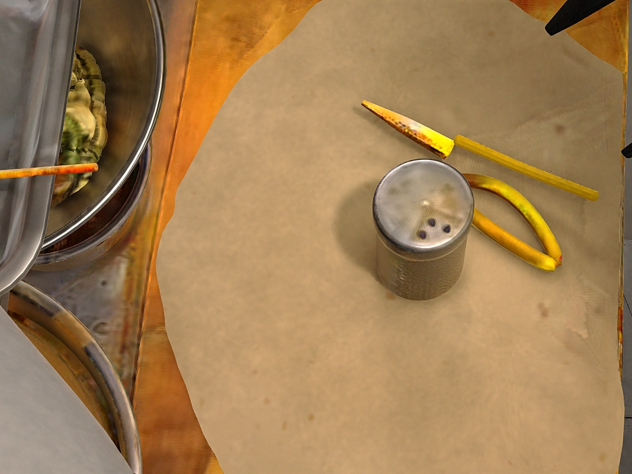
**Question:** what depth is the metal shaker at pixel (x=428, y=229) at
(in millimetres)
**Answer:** About 1107 millimeters

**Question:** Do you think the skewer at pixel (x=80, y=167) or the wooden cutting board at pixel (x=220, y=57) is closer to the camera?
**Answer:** The skewer

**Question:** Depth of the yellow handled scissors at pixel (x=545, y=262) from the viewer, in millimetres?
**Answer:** About 1206 millimeters

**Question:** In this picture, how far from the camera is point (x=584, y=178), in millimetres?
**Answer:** About 1236 millimeters

